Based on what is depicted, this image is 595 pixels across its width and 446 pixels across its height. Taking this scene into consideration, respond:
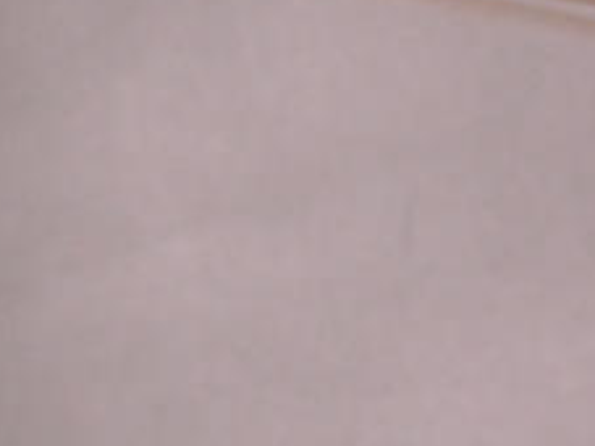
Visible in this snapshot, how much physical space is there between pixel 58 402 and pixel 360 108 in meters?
0.11

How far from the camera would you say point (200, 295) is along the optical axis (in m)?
0.30

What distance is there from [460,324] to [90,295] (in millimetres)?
98

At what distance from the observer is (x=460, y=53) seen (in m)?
0.32

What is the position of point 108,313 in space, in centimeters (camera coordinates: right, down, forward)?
(-4.8, 2.3, 29.4)

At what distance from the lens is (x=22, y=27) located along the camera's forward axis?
295 mm

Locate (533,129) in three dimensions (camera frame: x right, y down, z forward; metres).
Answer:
(0.064, -0.025, 0.317)

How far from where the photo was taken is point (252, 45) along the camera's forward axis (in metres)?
0.30

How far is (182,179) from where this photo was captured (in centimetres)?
29.9

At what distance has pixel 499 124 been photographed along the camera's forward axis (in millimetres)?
315

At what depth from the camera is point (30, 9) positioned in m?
0.29

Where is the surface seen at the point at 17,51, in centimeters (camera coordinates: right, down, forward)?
(-7.1, -4.3, 29.4)

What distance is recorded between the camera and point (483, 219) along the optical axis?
0.31 meters

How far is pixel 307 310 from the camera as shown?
0.30 m
